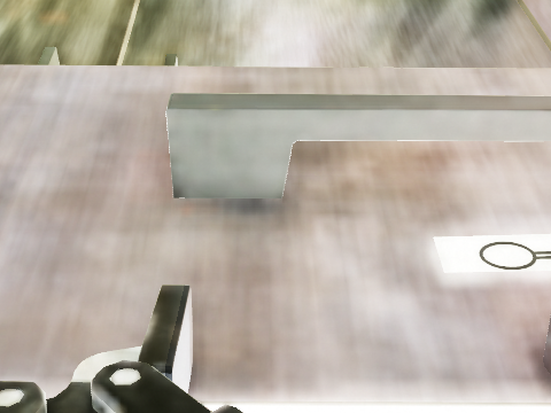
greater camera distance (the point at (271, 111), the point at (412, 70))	The point at (412, 70)
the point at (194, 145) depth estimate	18 centimeters
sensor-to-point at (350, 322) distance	17 centimeters
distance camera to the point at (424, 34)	66 centimeters
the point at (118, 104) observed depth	24 centimeters
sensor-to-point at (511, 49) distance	64 centimeters
